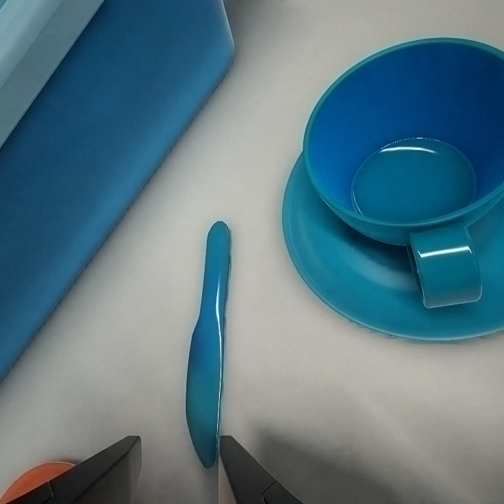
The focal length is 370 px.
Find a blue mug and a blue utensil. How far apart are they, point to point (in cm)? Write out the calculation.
Blue mug: pixel (394, 125), depth: about 13.5 cm
Blue utensil: pixel (204, 422), depth: about 15.0 cm
Difference in the image plane: about 13.7 cm
Depth difference = 15.0 - 13.5 = 1.5 cm
Total distance = sqrt(difference in the image plane^2 + depth difference^2) = sqrt(13.7^2 + 1.5^2) = 13.8 cm
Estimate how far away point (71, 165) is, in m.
0.163
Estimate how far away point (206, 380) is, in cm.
15.4
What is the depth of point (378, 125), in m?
0.135
